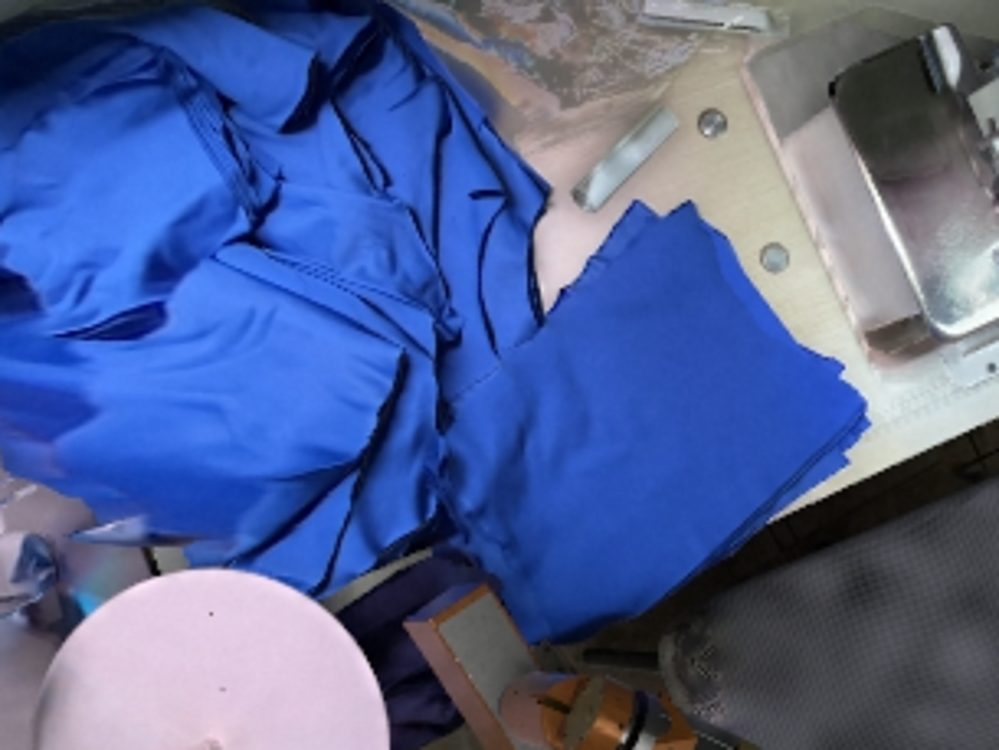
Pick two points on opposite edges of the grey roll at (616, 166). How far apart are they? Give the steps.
Actual size ≈ 10.5 cm
Opposite edges: (578, 206), (672, 111)
Apparent size = √((672 − 578)² + (206 − 111)²) = 134 px
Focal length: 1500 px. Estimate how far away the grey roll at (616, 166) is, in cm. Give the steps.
Depth = focal length × actual size / apparent size = 1500 × 10.5 / 134 = 117.5 cm
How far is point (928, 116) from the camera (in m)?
1.150
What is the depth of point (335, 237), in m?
1.141
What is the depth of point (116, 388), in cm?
109.4
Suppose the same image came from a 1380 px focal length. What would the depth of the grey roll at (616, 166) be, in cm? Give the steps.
Depth = focal length × actual size / apparent size = 1380 × 10.5 / 134 = 108.1 cm
